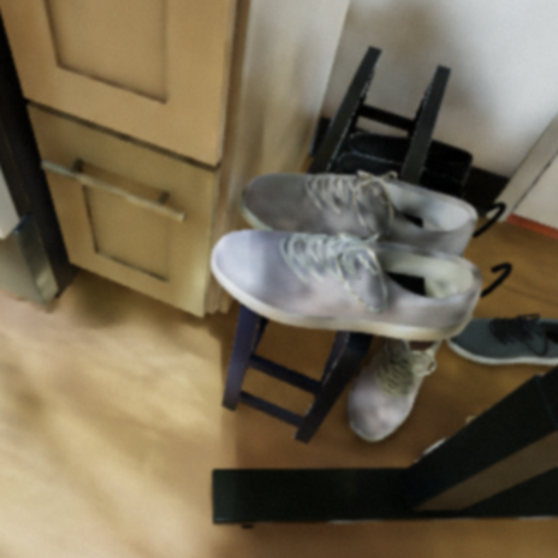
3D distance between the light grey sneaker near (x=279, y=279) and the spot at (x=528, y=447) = 11 in
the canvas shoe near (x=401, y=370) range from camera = 34 in
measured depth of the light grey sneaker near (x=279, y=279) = 22 in
